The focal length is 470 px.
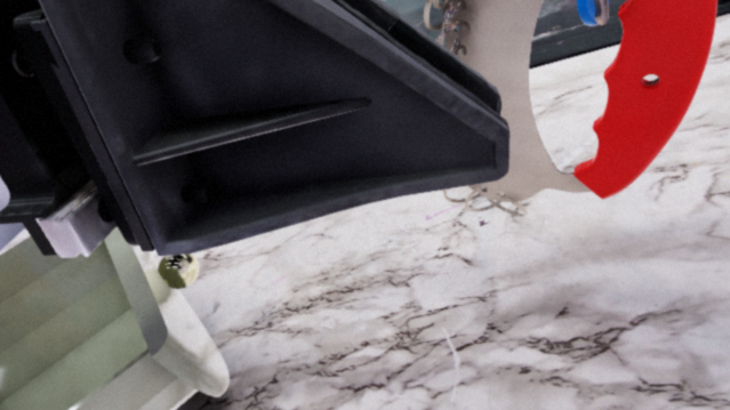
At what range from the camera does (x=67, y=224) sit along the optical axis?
9.1 centimetres

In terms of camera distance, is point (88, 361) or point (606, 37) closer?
point (88, 361)

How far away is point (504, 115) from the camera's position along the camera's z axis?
19.8cm

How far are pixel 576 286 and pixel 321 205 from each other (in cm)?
18.0

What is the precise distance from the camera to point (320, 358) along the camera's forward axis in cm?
26.3

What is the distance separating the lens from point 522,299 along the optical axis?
24.2 cm

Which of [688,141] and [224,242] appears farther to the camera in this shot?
[688,141]

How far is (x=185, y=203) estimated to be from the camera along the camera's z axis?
10.9cm

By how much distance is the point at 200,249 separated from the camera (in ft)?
0.336

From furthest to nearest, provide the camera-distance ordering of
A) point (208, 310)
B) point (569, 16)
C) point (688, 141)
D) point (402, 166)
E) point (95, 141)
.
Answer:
point (569, 16)
point (208, 310)
point (688, 141)
point (402, 166)
point (95, 141)

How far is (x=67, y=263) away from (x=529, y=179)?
30.5 centimetres

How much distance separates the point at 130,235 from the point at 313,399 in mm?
172

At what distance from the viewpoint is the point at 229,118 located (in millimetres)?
102

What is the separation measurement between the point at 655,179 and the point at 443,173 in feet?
0.731

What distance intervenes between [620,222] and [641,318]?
0.065 m

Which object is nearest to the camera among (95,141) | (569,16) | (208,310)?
(95,141)

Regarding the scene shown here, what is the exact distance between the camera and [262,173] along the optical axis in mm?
112

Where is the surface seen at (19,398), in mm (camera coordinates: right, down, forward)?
(-210, 118, 295)

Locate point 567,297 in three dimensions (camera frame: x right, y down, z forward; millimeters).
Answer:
(102, 46, 232)

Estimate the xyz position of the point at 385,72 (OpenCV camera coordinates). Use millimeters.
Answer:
(4, -28, 98)

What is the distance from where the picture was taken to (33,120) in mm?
99

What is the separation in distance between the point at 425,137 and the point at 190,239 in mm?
56

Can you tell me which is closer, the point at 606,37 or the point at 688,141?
the point at 688,141
